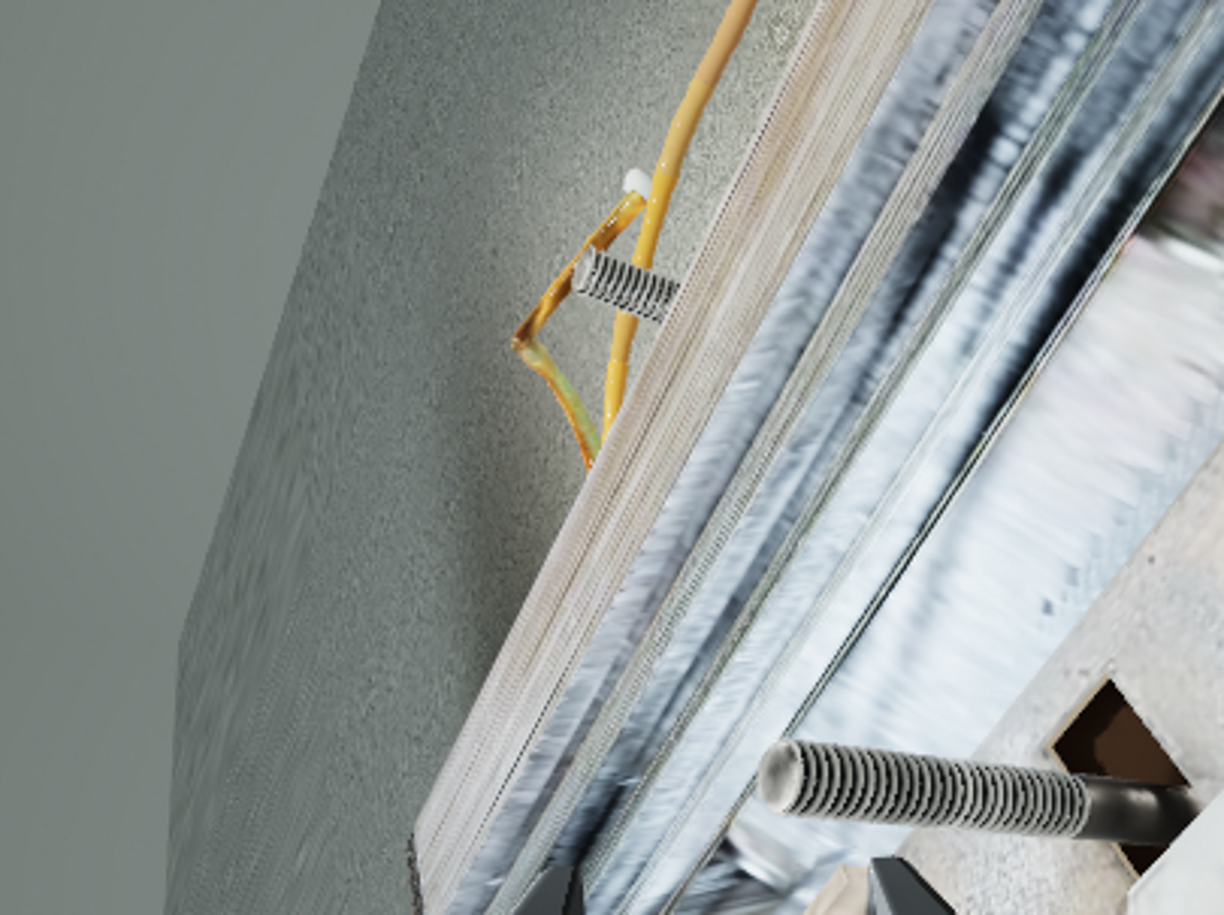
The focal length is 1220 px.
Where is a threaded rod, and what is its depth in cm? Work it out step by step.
Position in the image: (917, 798)
Endpoints: (976, 832), (984, 761)
Apparent span = √((984 - 976)² + (832 - 761)²) = 71 px
Actual span ≈ 1.2 cm
Distance = focal length × actual span / apparent span = 1220 × 1.2 / 71 = 20.6 cm
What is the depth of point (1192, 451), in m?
0.22
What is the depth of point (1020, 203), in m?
0.19
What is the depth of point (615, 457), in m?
0.26
